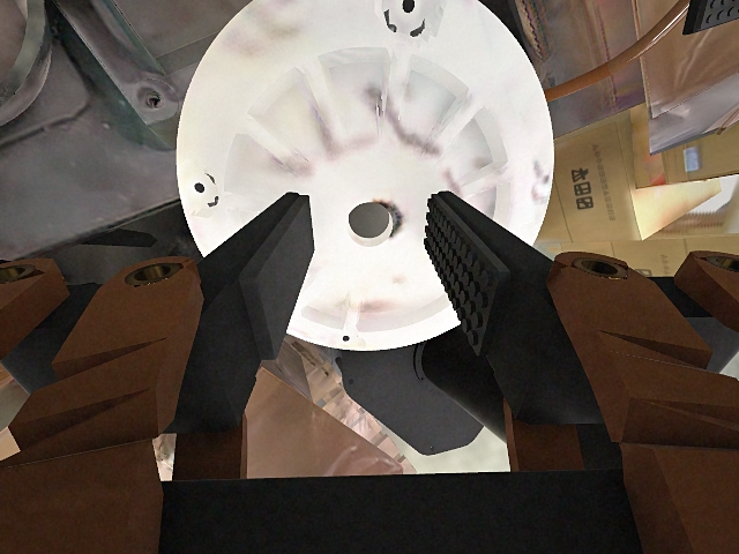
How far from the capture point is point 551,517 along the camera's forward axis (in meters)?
0.018

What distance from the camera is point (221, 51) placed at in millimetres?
82

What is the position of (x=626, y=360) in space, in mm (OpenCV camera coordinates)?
(21, 7, 23)

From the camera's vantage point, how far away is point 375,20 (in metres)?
0.077

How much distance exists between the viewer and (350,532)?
0.018 m

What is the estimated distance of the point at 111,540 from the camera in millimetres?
14

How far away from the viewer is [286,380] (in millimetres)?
584

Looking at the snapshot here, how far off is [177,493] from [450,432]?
88.0 centimetres

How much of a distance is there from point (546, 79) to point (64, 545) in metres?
0.631

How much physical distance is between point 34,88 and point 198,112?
256 millimetres

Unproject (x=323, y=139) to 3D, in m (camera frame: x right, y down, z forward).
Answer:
(-0.014, -0.043, 0.088)

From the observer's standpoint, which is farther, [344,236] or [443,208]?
[344,236]

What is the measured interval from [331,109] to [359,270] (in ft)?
0.178

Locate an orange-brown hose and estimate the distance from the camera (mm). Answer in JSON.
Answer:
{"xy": [671, 20], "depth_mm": 181}

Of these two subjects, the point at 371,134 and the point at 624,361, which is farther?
the point at 371,134

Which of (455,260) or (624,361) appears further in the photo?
(455,260)

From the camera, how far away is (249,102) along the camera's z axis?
0.272ft

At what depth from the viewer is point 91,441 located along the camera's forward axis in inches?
0.73
